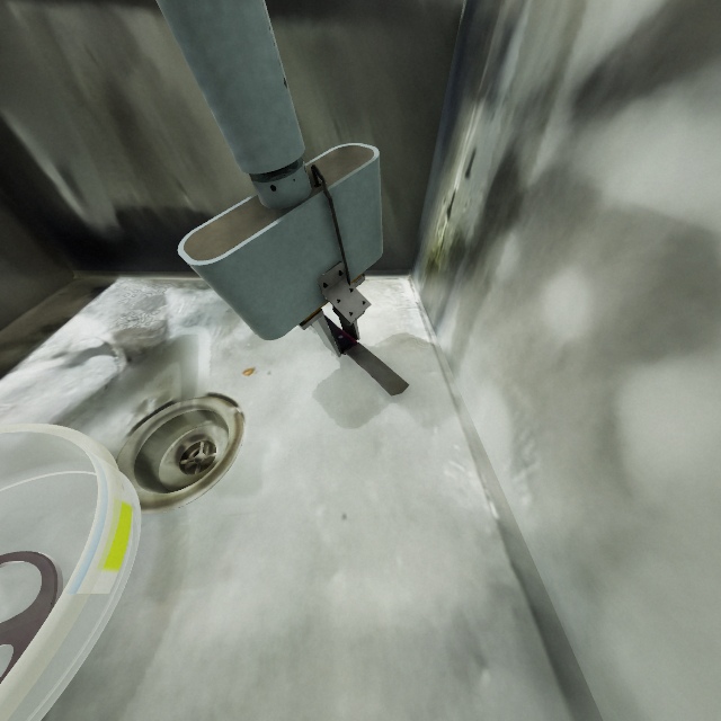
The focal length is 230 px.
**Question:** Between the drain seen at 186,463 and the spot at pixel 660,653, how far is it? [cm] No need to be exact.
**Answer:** about 39 cm

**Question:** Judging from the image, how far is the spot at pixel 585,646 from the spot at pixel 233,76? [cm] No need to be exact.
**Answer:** about 36 cm

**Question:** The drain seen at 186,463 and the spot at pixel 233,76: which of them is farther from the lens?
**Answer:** the drain seen at 186,463

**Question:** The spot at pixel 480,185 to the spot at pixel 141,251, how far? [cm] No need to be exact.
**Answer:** about 53 cm

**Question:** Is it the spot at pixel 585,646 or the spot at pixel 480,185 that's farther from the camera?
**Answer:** the spot at pixel 480,185

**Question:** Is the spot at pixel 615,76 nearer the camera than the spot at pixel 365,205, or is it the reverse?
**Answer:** the spot at pixel 615,76

